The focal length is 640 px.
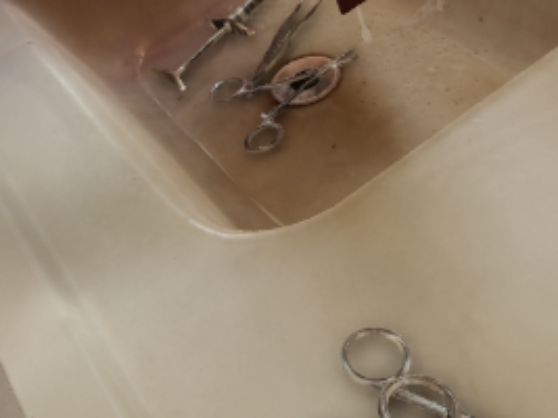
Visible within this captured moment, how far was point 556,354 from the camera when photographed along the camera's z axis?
0.230m

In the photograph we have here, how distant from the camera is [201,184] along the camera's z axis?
0.488 m

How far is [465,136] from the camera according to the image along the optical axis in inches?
12.56

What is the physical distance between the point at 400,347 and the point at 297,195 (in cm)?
23.1

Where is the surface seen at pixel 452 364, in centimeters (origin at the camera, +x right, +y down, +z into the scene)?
(6.8, 6.0, 24.0)

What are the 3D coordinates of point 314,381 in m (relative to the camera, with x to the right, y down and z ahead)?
(0.015, 0.070, 0.253)

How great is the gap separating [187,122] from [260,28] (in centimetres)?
12.2

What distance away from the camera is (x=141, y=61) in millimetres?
641

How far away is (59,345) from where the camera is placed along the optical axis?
0.942 feet

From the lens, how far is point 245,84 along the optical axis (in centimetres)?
56.4

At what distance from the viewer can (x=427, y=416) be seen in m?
0.229

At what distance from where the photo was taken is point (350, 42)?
567mm

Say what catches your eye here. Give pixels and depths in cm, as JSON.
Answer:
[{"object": "silver metal syringe", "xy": [253, 5], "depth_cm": 63.1}, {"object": "silver tweezers", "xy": [281, 47], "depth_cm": 57.6}]
